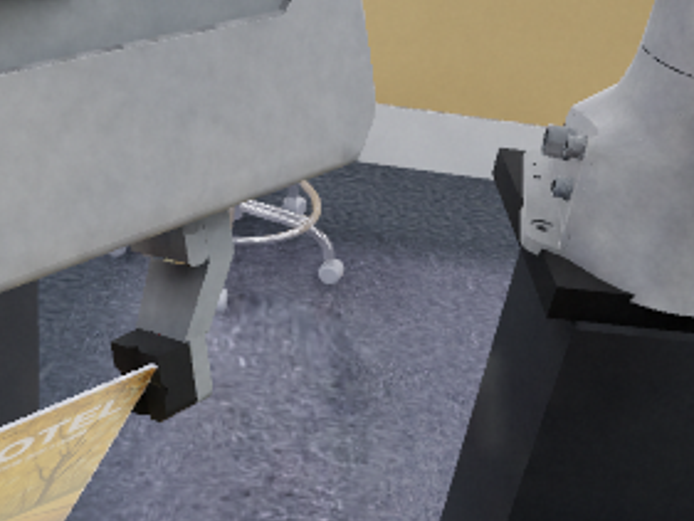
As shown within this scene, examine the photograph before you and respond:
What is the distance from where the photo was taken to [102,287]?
1900 millimetres

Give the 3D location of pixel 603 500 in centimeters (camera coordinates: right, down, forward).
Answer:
(18.0, 17.0, 73.6)

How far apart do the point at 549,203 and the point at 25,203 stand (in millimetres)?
593

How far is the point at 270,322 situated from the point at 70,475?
1.64 meters

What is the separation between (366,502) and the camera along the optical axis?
1.53 m

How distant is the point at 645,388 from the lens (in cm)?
68.5

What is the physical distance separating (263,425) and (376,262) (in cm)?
59.4

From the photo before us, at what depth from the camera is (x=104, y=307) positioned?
6.059 ft

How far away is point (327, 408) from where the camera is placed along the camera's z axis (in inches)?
67.12

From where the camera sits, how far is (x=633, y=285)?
0.66 meters

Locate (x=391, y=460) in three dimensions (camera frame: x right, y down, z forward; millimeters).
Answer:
(69, 316, 1621)

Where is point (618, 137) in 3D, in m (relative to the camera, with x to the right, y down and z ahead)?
(0.166, -0.075, 0.650)

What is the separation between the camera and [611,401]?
2.260ft

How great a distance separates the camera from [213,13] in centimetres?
21.7

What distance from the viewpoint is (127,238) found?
0.674 feet
